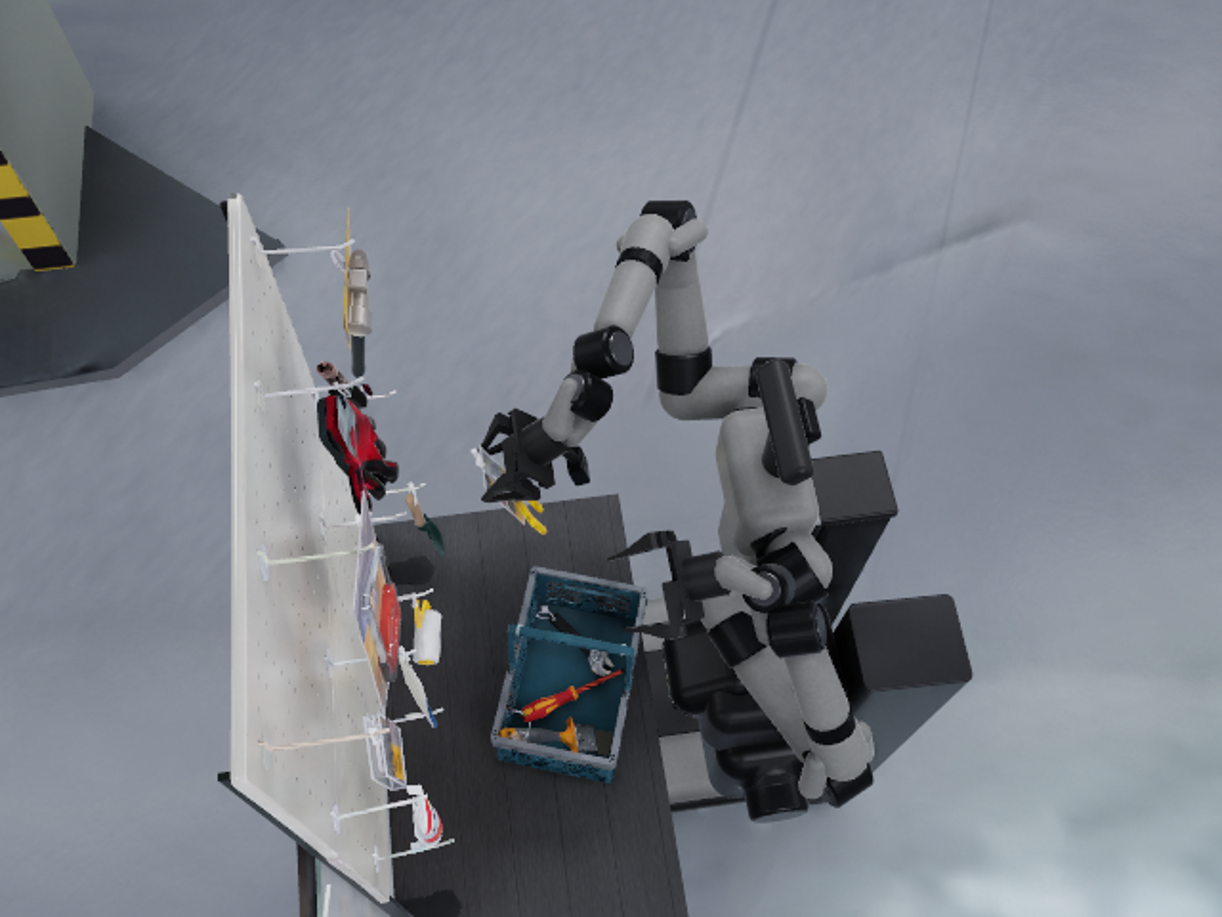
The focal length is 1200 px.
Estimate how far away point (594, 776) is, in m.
1.980
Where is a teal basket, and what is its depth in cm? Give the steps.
Location: (541, 654)
Edges: (548, 769), (585, 575)
Size in pixels = √((585 - 548)² + (769 - 575)²) = 197 px
Physical size ≈ 33.0 cm
Distance from the camera = focal length · physical size / size in pixels = 1200 · 33.0 / 197 = 201.0 cm
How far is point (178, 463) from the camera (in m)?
3.197
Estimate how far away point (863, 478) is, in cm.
184.2
